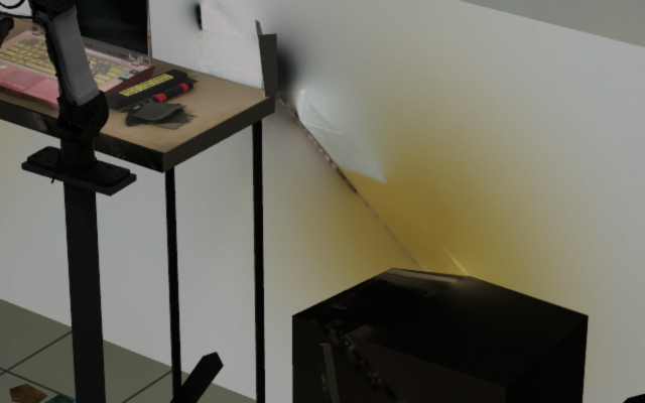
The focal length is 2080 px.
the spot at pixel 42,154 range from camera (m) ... 3.9
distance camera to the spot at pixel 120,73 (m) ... 4.3
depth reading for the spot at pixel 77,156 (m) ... 3.8
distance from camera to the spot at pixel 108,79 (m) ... 4.2
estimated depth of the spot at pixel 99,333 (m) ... 4.0
